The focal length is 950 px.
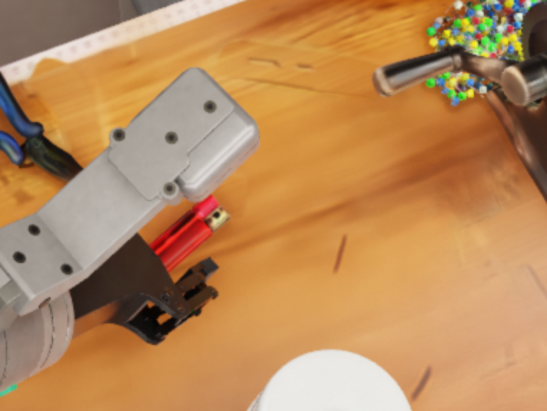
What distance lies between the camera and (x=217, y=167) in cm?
38.1

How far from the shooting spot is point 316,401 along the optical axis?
41.9 cm

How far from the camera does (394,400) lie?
0.42 m

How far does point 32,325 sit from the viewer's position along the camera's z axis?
15.44 inches

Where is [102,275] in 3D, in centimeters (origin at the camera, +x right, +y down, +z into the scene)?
(-8.4, 3.4, 46.5)

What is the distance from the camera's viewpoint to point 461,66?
566 millimetres

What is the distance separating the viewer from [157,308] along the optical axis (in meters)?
0.51

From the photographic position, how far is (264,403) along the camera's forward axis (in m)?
0.42

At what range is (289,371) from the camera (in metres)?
0.42

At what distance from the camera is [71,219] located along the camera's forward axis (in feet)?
1.24
